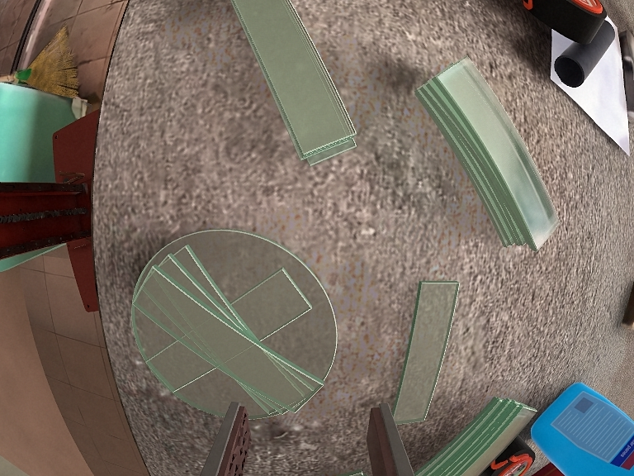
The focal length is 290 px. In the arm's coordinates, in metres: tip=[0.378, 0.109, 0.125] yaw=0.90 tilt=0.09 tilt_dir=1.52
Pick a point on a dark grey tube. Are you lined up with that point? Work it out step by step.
Dark grey tube: at (574, 67)
Where the gripper would land: (302, 334)
Offset right in the image ≈ 0.251 m
Offset up in the image ≈ 0.221 m
Image right, in the arm's axes = (cos(yaw), sin(yaw)) = (cos(0.90), sin(0.90)) = (0.622, 0.783)
Image up, in the arm's axes = (-sin(yaw), cos(yaw)) = (-0.783, 0.622)
Move = offset right · image right + offset up · image up = 0.251 · (0.622, 0.783) + 0.221 · (-0.783, 0.622) = (-0.017, 0.334) m
Target = tip + move = (0.378, 0.109) + (-0.017, 0.334) = (0.361, 0.443) m
Distance to move = √((-0.017)² + 0.334²) = 0.334 m
Lined up (within 0.02 m)? 0.334 ≥ 0.02, so no
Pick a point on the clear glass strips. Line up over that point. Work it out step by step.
Clear glass strips: at (320, 101)
Where the gripper would land: (302, 334)
Offset right in the image ≈ 0.009 m
Offset up in the image ≈ 0.133 m
Image right, in the arm's axes = (cos(yaw), sin(yaw)) = (cos(0.90), sin(0.90)) = (0.622, 0.783)
Image up, in the arm's axes = (-sin(yaw), cos(yaw)) = (-0.783, 0.622)
Move = offset right · image right + offset up · image up = 0.009 · (0.622, 0.783) + 0.133 · (-0.783, 0.622) = (-0.099, 0.090) m
Target = tip + move = (0.378, 0.109) + (-0.099, 0.090) = (0.279, 0.199) m
Distance to move = √((-0.099)² + 0.090²) = 0.134 m
Already lined up (within 0.02 m)? 0.134 ≥ 0.02, so no
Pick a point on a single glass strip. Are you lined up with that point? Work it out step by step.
Single glass strip: at (428, 355)
Where the gripper would land: (302, 334)
Offset right in the image ≈ 0.088 m
Offset up in the image ≈ -0.024 m
Image right, in the arm's axes = (cos(yaw), sin(yaw)) = (cos(0.90), sin(0.90)) = (0.622, 0.783)
Image up, in the arm's axes = (-sin(yaw), cos(yaw)) = (-0.783, 0.622)
Move = offset right · image right + offset up · image up = 0.088 · (0.622, 0.783) + (-0.024) · (-0.783, 0.622) = (0.074, 0.054) m
Target = tip + move = (0.378, 0.109) + (0.074, 0.054) = (0.452, 0.163) m
Distance to move = √(0.074² + 0.054²) = 0.092 m
Lined up (within 0.02 m)? 0.092 ≥ 0.02, so no
